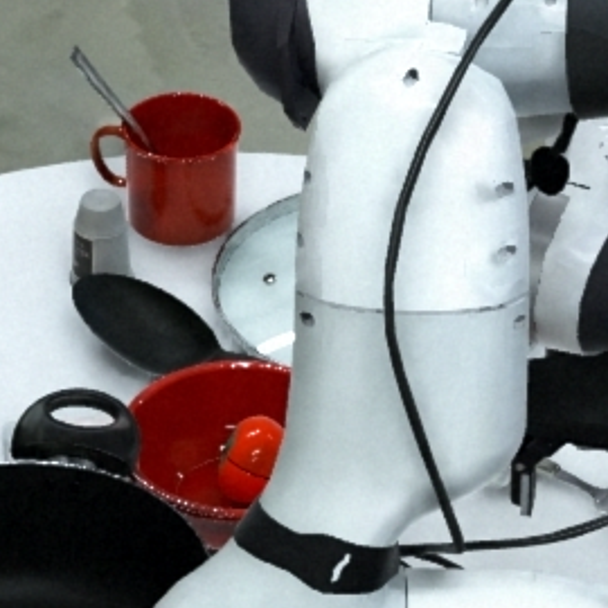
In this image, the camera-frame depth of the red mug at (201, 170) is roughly 10.5 ft.
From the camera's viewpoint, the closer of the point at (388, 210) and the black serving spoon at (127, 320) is the point at (388, 210).
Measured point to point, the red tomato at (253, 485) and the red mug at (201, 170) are 1.1 ft apart.
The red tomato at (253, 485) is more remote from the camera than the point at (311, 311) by 2.9 ft.
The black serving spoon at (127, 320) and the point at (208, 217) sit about 0.4 ft from each other.
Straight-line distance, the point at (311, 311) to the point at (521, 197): 0.4 ft.
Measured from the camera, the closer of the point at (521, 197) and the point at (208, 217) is the point at (521, 197).
